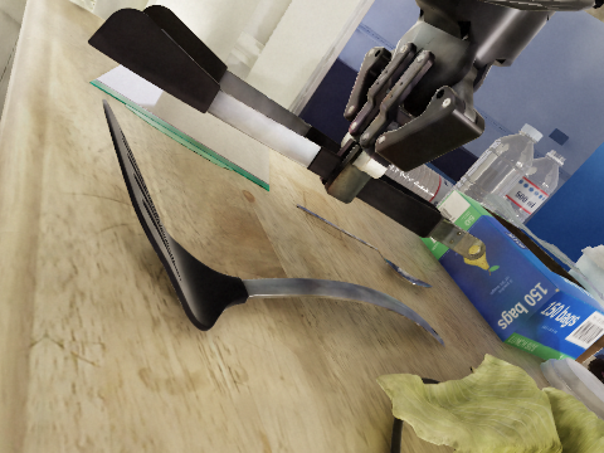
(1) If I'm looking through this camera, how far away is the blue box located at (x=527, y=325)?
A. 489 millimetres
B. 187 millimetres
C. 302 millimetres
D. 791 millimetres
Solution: A
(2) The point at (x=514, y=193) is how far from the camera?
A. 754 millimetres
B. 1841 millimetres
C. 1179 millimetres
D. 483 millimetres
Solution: A
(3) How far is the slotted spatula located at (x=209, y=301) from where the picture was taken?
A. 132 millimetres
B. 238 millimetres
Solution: B
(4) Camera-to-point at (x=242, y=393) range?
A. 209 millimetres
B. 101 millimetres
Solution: A
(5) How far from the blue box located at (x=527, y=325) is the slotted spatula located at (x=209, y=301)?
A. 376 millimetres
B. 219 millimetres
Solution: A
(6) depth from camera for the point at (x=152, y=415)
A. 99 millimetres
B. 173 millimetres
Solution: B
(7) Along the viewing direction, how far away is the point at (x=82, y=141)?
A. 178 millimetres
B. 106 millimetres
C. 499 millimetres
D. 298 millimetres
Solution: D
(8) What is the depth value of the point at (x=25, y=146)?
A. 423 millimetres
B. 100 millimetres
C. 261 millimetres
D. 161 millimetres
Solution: C
